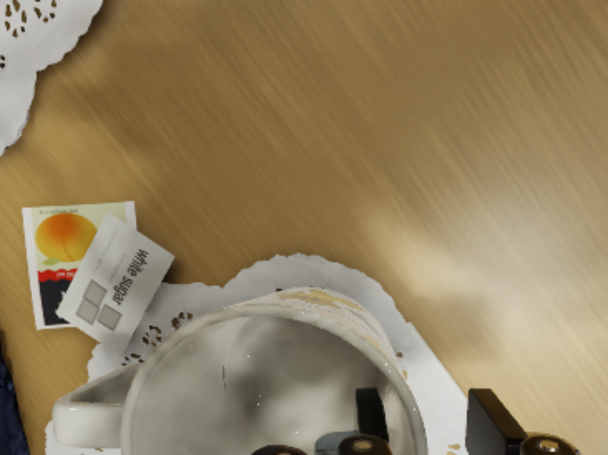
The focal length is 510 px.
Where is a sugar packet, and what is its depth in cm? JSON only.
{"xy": [120, 274], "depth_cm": 23.5}
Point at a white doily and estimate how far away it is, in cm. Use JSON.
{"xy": [68, 29], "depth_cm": 21.6}
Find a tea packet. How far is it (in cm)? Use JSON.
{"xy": [50, 233], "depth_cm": 23.9}
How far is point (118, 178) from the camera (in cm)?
23.3
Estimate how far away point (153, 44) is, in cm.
22.0
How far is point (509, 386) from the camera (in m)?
0.234
